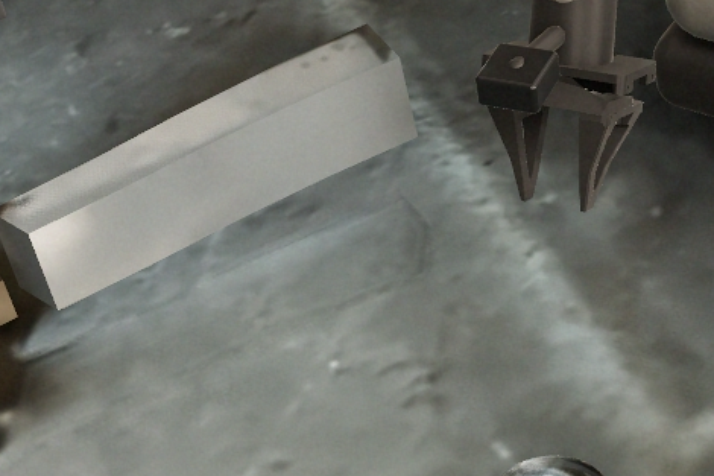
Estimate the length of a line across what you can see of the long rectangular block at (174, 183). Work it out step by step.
Actual size ≈ 34.2 cm
Endpoints: (10, 263), (403, 73)
Size in pixels = √((403 - 10)² + (263 - 73)²) = 437 px
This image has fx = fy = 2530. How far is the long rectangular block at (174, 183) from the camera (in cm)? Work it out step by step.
Depth = focal length · actual size / size in pixels = 2530 · 34.2 / 437 = 198.0 cm
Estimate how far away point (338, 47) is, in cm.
200.1
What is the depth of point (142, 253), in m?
1.993
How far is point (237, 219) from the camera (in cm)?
201.5
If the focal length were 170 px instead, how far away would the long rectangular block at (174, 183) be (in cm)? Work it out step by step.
Depth = focal length · actual size / size in pixels = 170 · 34.2 / 437 = 13.3 cm
